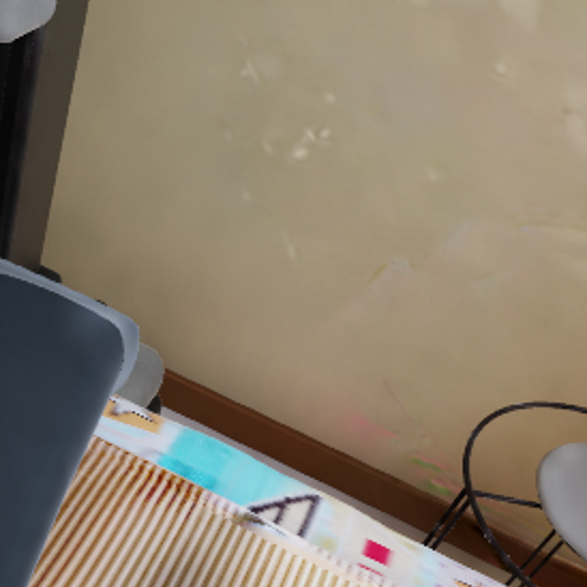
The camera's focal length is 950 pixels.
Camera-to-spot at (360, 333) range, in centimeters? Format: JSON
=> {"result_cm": 131.9}
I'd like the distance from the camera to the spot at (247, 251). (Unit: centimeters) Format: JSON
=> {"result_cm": 130.8}
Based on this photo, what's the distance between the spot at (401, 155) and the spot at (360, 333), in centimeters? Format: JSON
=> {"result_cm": 25.9}
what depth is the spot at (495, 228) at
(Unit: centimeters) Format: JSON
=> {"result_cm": 119.5}
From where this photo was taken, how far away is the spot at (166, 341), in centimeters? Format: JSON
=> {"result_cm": 142.3}
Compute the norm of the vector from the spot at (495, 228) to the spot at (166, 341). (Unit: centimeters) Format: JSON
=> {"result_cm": 51.1}
